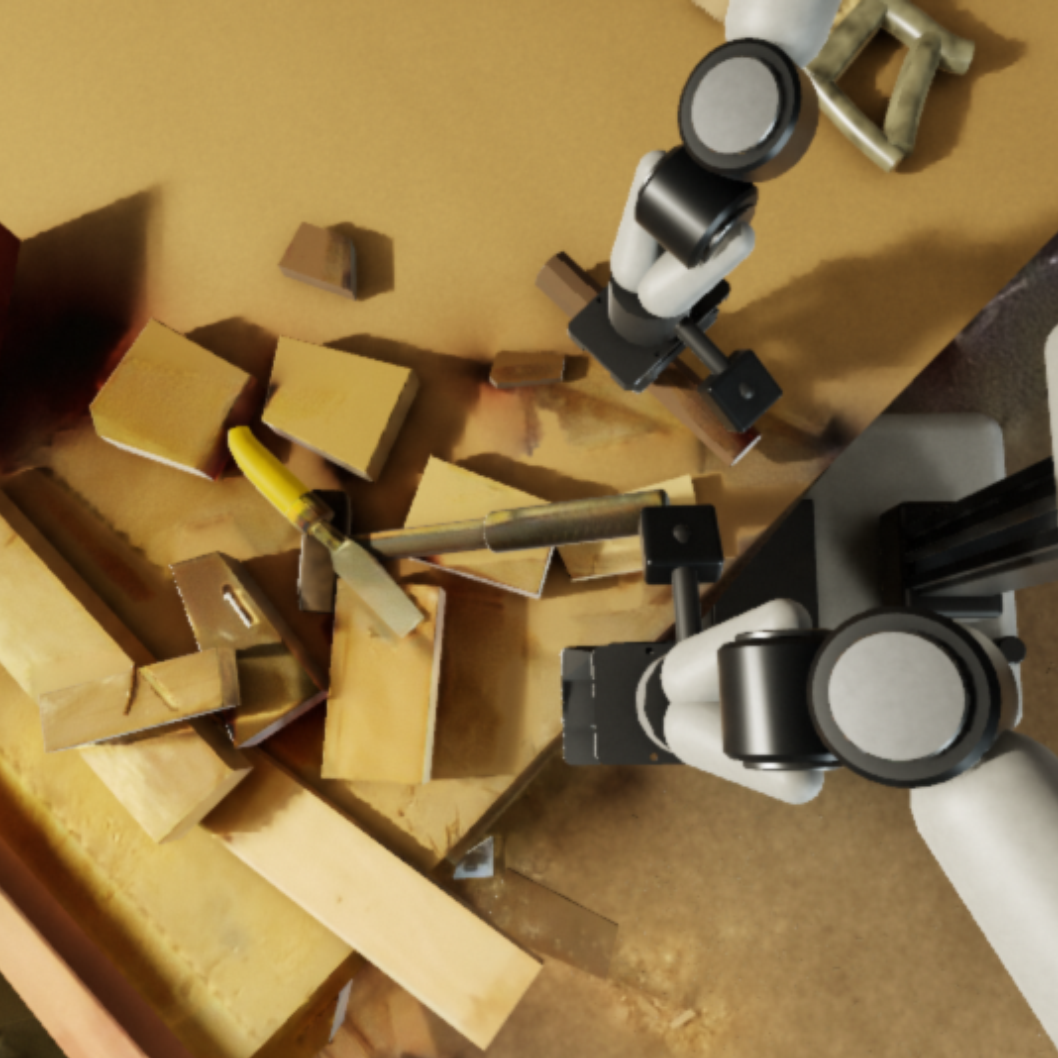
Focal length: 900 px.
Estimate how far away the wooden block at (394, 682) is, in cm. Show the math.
Real span: about 8.1 cm
Edge pixels: (331, 677), (437, 686)
Span in the image = sqrt((437 - 331)^2 + (686 - 677)^2) = 106 px
Depth = focal length * real span / span in the image = 900 * 8.1 / 106 = 68.8 cm
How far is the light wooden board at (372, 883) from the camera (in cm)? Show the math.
Real span: about 7.6 cm
Edge pixels: (336, 933), (398, 850)
Span in the image = sqrt((398 - 336)^2 + (933 - 850)^2) = 104 px
Depth = focal length * real span / span in the image = 900 * 7.6 / 104 = 65.8 cm
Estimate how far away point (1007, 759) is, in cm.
30.1
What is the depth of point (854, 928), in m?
1.406
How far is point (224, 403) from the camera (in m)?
0.726
